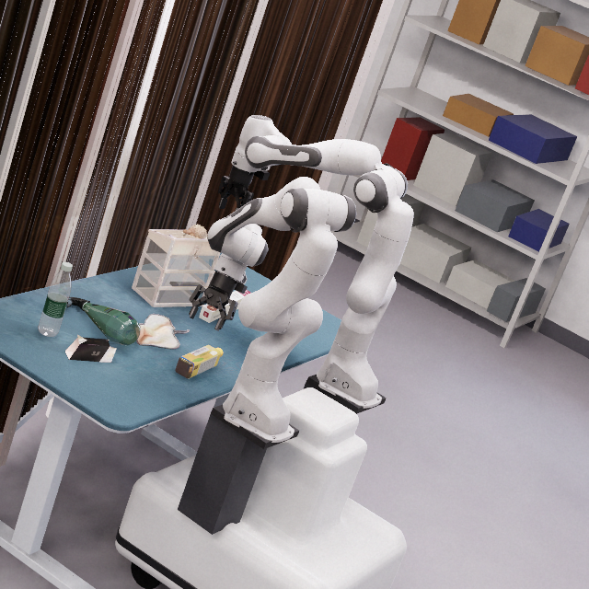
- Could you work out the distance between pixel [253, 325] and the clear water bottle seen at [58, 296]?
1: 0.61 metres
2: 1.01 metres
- 1: 0.61 metres
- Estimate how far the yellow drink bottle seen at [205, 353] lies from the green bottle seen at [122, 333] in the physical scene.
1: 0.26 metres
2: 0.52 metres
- 1: 0.26 metres
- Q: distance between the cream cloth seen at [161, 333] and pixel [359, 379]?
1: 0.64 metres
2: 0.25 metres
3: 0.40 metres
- 1: 0.64 metres
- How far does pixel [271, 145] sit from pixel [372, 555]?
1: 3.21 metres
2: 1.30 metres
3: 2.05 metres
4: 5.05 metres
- 2: 1.30 metres
